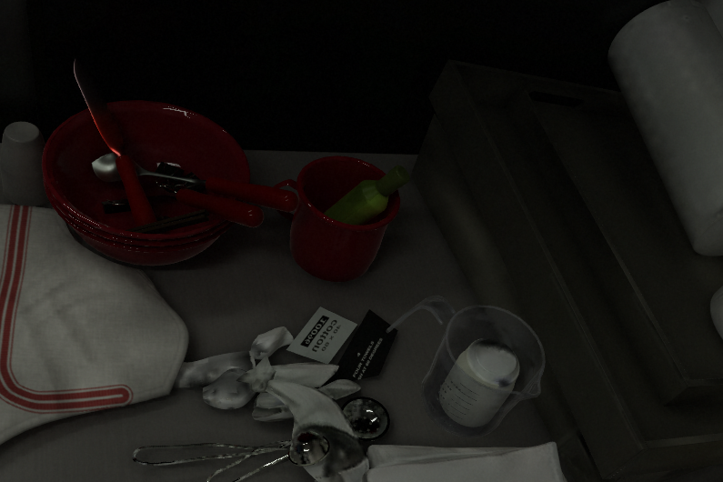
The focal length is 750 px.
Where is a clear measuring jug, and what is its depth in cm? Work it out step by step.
Pixel: (452, 404)
Opposite edges: (425, 299), (509, 411)
Size in the image = sqrt((509 - 425)^2 + (411 - 299)^2) = 140 px
Physical size: about 11.1 cm
Distance = focal length * physical size / size in the image = 750 * 11.1 / 140 = 59.5 cm
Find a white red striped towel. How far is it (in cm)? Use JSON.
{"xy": [47, 318], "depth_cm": 56.3}
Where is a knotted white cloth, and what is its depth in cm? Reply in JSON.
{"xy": [321, 345], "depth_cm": 63.6}
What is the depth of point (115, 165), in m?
0.657
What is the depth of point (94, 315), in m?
0.578
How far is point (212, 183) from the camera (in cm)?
62.1
